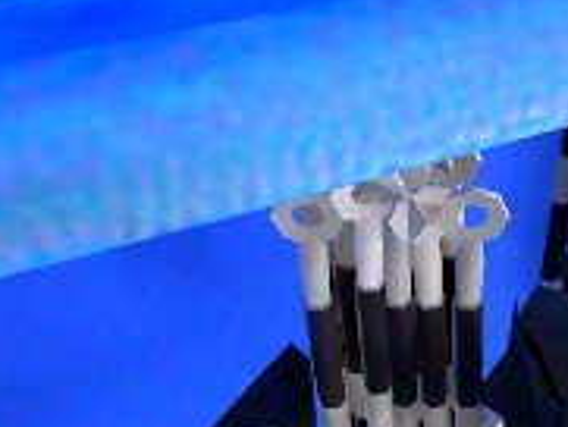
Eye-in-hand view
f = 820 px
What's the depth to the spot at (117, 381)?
168 mm
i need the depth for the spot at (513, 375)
102 mm
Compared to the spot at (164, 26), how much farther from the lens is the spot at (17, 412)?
68 mm
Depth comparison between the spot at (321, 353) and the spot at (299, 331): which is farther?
the spot at (299, 331)
